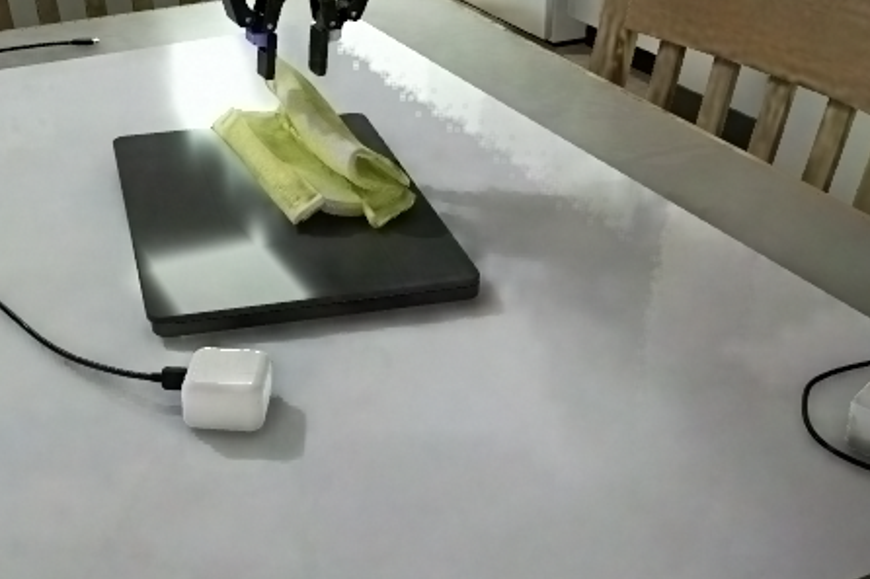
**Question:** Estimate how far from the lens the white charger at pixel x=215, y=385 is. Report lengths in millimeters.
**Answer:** 673 mm

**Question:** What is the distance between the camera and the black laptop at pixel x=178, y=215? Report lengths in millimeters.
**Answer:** 897 mm

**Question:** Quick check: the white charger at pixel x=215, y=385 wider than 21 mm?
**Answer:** Yep

